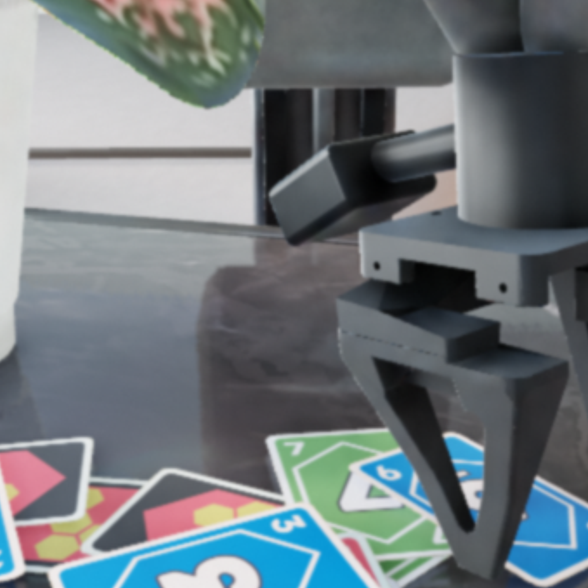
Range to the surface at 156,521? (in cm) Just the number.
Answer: 36.4
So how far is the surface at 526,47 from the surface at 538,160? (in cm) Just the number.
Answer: 3.1
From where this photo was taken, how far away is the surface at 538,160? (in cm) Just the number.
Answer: 29.5
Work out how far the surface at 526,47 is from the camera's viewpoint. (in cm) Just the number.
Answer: 30.2
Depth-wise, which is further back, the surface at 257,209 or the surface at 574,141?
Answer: surface at 257,209
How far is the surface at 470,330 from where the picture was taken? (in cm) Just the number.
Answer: 29.1
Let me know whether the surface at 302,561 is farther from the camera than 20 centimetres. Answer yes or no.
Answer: yes
